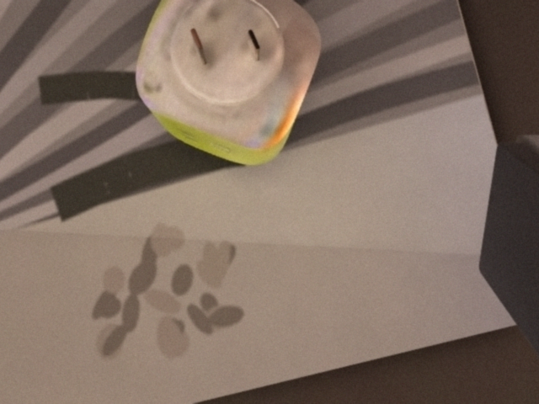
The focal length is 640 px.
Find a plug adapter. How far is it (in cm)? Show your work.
Pixel: (193, 63)
Edge pixels: (145, 34), (303, 97)
Size in the image = √((303 - 145)² + (97 - 34)²) = 170 px
Real size ≈ 5.6 cm
Depth = focal length · real size / size in the image = 640 · 5.6 / 170 = 21.1 cm
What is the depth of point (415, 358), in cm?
28.3
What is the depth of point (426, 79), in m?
0.280
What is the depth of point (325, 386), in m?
0.281
